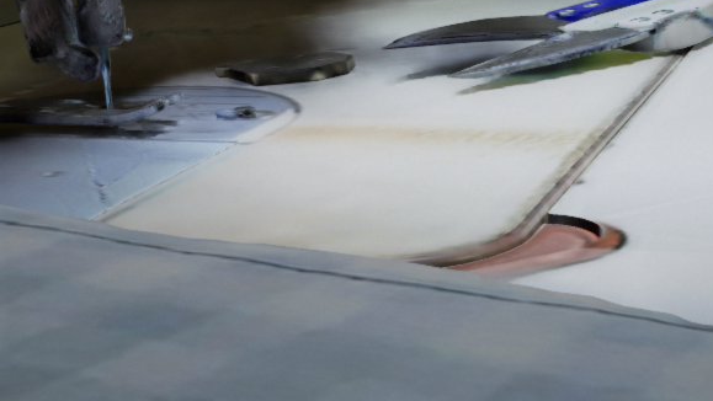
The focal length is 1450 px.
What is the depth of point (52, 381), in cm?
12.3
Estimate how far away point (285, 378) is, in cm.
12.1
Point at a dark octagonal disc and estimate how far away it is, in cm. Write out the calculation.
Pixel: (280, 65)
Endpoints: (216, 75), (354, 63)
Size in the image = √((354 - 216)² + (75 - 63)²) = 139 px
True size ≈ 2.7 cm
Depth = focal length × true size / size in the image = 1450 × 2.7 / 139 = 28.2 cm
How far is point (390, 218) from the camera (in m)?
0.179
